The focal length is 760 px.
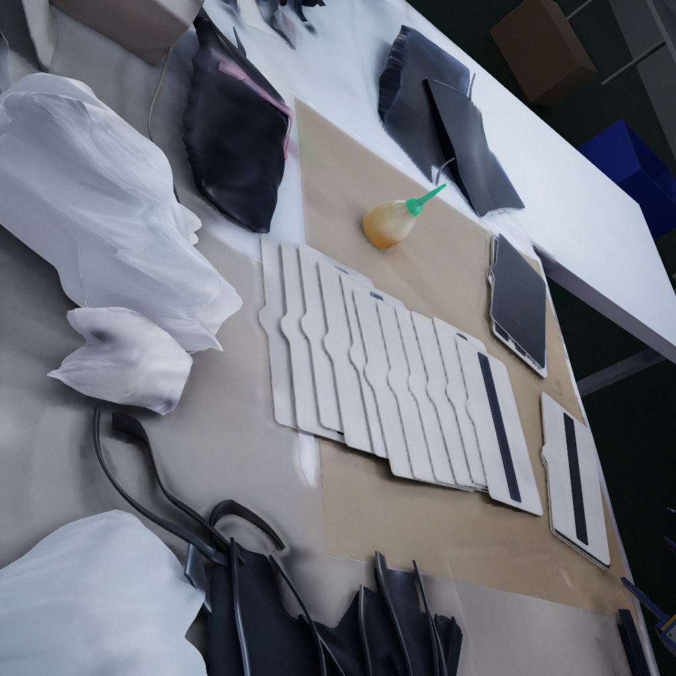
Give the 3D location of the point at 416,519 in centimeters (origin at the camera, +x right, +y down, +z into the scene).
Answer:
(10.2, 23.5, 99.3)

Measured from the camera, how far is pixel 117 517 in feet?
2.127

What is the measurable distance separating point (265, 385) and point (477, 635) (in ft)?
1.387

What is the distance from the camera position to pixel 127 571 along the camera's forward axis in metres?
0.611

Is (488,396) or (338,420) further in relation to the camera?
(488,396)

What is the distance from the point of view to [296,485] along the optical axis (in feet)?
2.848

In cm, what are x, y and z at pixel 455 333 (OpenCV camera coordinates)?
(19.5, -0.7, 126.7)

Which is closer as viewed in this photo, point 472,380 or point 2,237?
point 2,237

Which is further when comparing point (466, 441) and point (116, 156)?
point (466, 441)

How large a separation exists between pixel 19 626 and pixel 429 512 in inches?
23.14

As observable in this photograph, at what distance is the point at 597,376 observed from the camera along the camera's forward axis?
2.453 metres

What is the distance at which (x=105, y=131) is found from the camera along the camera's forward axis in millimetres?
684

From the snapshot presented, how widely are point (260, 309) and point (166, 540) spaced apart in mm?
340

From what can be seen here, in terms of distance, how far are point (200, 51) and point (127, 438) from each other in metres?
0.566

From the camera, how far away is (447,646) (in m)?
0.907

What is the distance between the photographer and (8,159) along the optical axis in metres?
0.662

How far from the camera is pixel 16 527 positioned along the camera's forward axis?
62.5 cm
